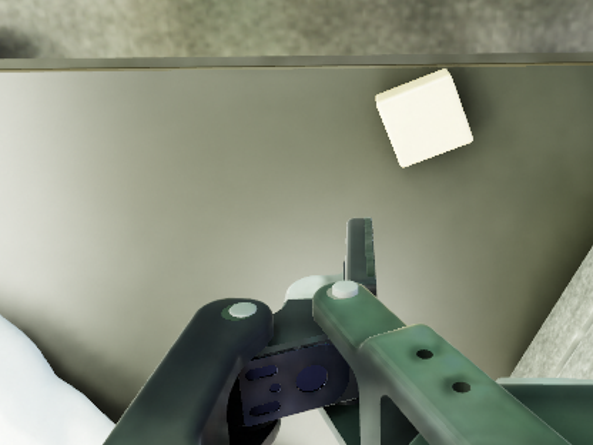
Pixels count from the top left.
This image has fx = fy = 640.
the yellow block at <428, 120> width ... 3.2 cm.
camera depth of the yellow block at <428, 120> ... 25.8 cm.
